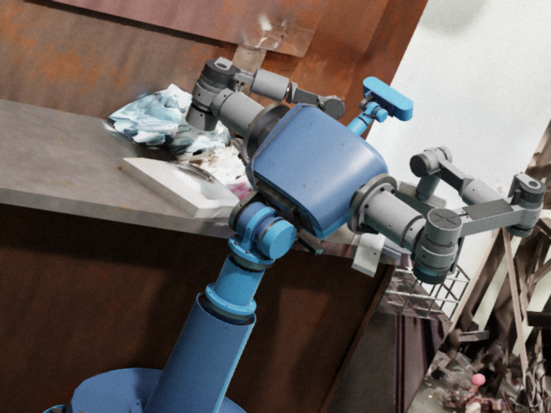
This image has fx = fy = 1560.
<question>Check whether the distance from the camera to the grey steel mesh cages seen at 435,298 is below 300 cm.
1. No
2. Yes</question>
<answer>1.</answer>
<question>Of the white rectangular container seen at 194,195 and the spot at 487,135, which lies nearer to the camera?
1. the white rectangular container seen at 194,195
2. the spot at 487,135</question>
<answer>1.</answer>
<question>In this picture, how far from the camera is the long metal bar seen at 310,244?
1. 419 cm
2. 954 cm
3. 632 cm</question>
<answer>1.</answer>
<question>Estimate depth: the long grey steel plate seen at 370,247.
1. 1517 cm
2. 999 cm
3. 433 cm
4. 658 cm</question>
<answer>3.</answer>
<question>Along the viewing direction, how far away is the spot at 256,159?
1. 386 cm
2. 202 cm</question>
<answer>1.</answer>
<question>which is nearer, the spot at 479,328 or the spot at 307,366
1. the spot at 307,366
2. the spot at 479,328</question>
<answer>1.</answer>
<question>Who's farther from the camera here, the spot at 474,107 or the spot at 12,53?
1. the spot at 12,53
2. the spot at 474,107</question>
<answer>2.</answer>
